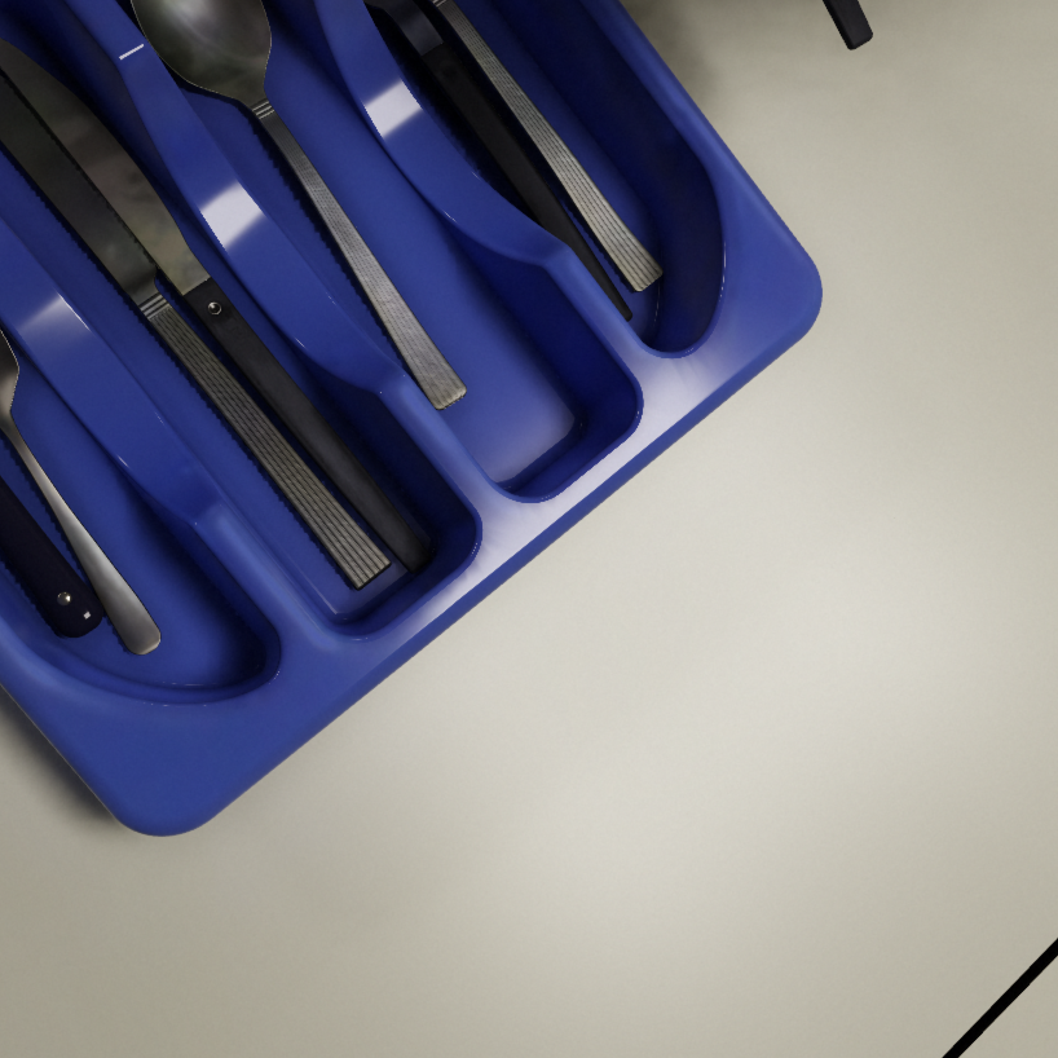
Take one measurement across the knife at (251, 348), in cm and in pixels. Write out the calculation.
Real size ≈ 21.0 cm
Edges: (11, 44), (423, 566)
Size in pixels = sqrt((423 - 11)^2 + (566 - 44)^2) = 665 px
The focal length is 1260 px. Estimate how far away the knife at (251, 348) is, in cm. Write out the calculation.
Depth = focal length * real size / size in pixels = 1260 * 21.0 / 665 = 39.8 cm
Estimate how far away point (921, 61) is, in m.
0.49
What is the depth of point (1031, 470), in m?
0.49
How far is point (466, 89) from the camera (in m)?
0.43
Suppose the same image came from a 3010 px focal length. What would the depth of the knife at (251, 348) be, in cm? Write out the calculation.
Depth = focal length * real size / size in pixels = 3010 * 21.0 / 665 = 95.1 cm
